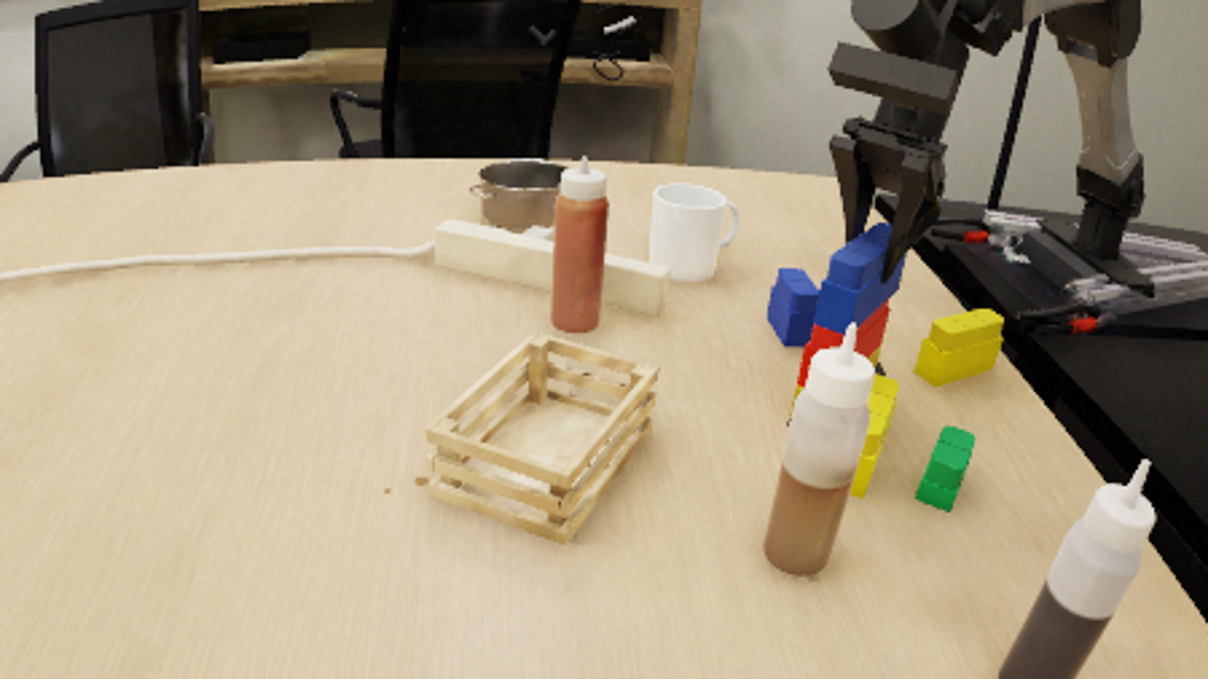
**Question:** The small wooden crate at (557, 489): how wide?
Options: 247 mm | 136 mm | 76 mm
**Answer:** 136 mm

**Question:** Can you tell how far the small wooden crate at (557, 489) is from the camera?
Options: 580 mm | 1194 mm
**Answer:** 580 mm

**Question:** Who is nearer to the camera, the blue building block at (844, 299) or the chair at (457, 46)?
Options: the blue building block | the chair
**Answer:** the blue building block

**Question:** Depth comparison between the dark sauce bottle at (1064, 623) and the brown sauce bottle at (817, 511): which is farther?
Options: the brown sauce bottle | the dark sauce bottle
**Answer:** the brown sauce bottle

